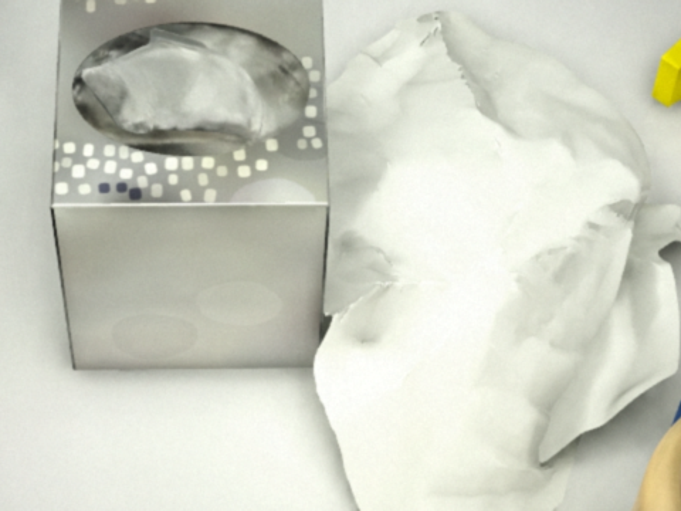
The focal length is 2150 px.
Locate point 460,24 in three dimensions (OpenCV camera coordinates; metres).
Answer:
(0.056, -0.108, 1.011)

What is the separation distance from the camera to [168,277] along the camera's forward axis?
0.86 m

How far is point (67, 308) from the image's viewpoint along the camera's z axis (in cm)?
87.6

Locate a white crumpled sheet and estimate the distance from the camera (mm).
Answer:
[647, 290], 902 mm

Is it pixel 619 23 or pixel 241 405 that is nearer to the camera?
pixel 241 405

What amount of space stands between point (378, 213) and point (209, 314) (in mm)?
86

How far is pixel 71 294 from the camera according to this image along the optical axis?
866mm

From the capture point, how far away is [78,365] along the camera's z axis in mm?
916

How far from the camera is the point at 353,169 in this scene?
93.1cm

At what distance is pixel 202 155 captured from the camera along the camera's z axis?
2.782ft

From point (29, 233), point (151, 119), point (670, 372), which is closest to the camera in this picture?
point (151, 119)

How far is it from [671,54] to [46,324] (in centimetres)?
30.9

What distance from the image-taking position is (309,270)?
2.810 feet

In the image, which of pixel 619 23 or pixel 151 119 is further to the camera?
pixel 619 23

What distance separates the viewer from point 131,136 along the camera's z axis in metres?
0.85

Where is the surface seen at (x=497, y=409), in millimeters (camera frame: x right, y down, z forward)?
(65, 64, 887)

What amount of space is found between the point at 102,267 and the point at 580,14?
30.5 cm

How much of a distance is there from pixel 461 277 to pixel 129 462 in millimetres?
159
